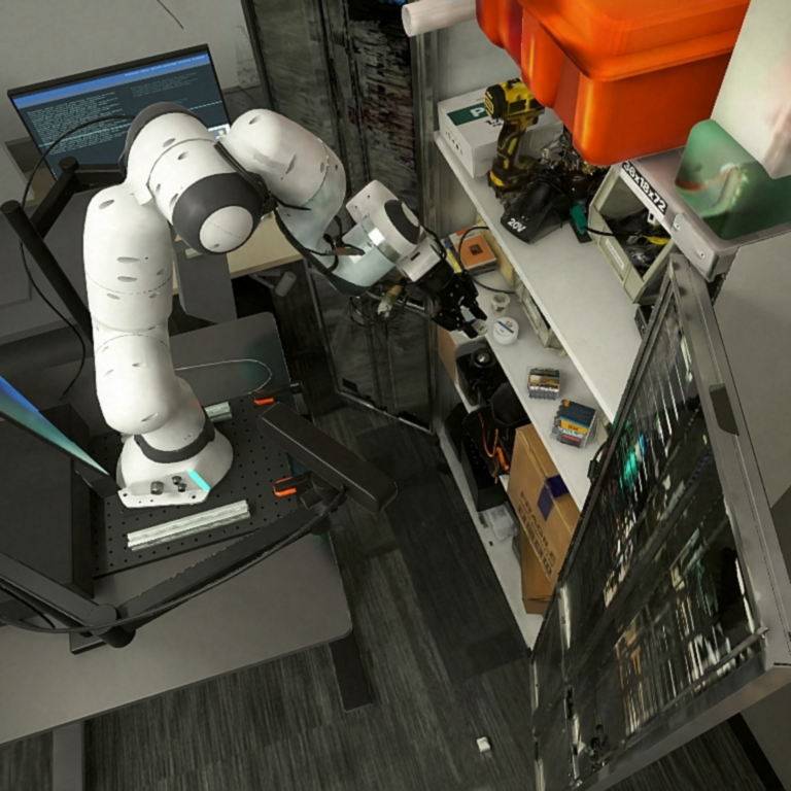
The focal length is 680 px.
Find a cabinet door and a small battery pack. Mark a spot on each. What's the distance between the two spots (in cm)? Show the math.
Cabinet door: pixel (634, 668), depth ≈ 86.7 cm
Small battery pack: pixel (541, 388), depth ≈ 142.4 cm
Gap in the image plane ≈ 36.2 cm
Depth gap = 142.4 - 86.7 = 55.7 cm
Distance = √(gap in the image plane² + depth gap²) = √(36.2² + 55.7²) = 66.4 cm
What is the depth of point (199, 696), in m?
2.16
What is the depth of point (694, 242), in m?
0.67
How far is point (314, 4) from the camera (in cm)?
135.2
